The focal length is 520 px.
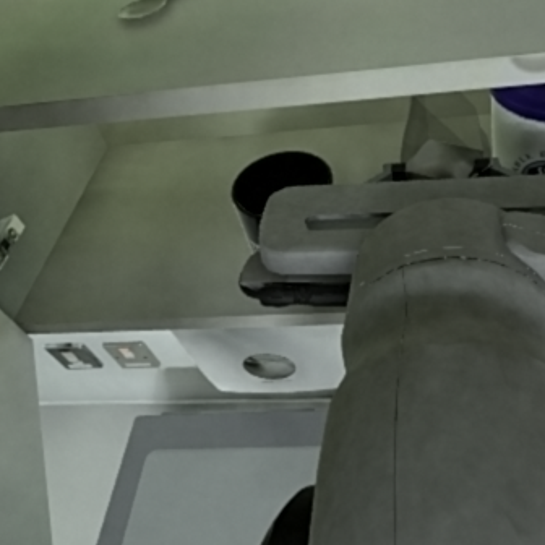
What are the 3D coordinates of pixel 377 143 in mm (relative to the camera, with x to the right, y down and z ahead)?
(118, -139, 554)

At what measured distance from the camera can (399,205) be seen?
267 mm

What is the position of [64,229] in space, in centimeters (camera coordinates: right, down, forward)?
(-21.1, -4.3, 57.4)

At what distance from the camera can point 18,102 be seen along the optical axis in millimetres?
336

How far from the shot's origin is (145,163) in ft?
2.046

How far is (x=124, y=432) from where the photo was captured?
1186 mm

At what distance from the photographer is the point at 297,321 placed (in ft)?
1.431

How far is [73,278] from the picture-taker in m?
0.520

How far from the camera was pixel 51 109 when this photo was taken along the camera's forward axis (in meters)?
0.333

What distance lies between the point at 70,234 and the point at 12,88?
232 millimetres

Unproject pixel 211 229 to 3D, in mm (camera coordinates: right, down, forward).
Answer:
(-55, -41, 522)

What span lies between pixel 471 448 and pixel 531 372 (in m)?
0.034

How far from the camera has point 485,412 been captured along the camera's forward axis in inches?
4.79

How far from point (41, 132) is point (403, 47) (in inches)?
15.75

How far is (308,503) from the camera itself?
0.235 m
